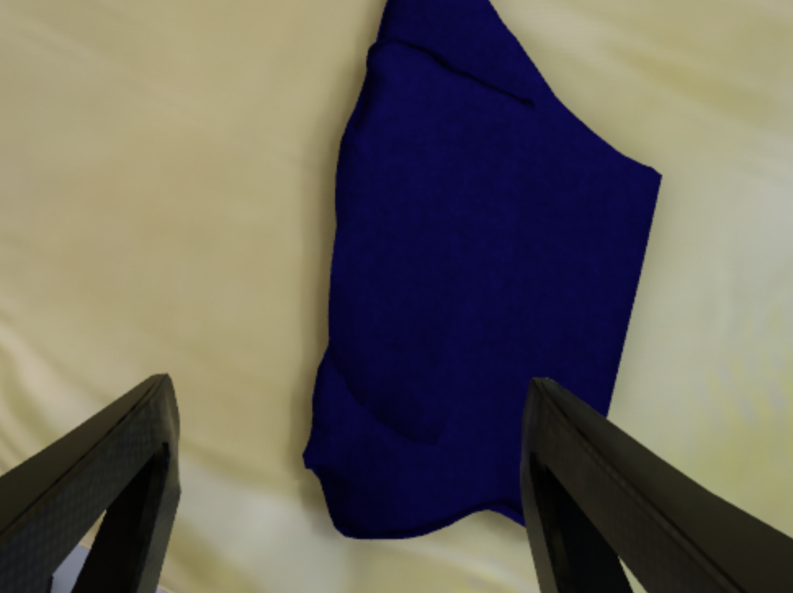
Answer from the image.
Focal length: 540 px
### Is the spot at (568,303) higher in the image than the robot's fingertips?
yes

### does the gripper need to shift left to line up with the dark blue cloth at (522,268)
no

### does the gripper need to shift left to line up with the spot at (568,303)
no

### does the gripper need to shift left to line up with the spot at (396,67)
no

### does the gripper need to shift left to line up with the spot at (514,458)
no

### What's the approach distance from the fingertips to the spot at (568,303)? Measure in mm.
51

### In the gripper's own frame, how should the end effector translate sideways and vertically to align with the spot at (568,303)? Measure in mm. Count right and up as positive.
[61, -10]

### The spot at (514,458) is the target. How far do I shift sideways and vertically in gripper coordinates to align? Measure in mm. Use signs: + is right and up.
[45, -41]

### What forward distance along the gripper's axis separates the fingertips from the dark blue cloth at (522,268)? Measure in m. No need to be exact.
0.06

